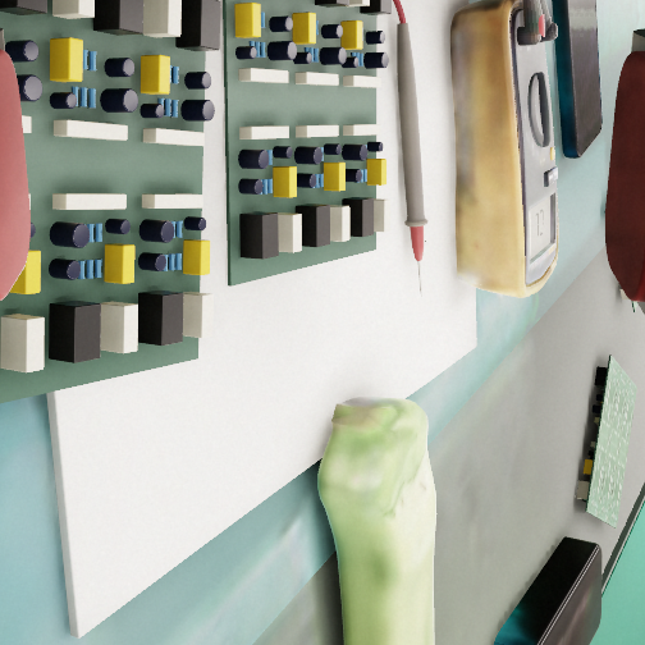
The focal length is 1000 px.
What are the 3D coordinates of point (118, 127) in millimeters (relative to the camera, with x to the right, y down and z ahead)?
(-68, -65, 329)

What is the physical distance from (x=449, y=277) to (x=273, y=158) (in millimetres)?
215

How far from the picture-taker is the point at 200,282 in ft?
1.269

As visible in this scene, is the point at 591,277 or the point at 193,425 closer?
the point at 193,425

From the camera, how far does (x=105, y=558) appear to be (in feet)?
1.181

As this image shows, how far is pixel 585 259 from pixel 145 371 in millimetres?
596

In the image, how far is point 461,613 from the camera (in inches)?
27.35

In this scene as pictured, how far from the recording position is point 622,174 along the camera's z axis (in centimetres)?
15.0

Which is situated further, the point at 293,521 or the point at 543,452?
the point at 543,452

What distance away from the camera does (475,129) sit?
0.582 meters

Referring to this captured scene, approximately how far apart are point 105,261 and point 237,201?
0.263 feet

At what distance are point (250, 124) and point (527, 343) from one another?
1.375ft

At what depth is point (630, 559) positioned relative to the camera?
1.141 meters

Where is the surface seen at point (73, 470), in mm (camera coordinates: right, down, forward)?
(-84, 49, 341)

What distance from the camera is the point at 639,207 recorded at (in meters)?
0.139

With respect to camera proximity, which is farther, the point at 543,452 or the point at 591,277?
the point at 591,277

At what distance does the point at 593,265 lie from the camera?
91.0cm
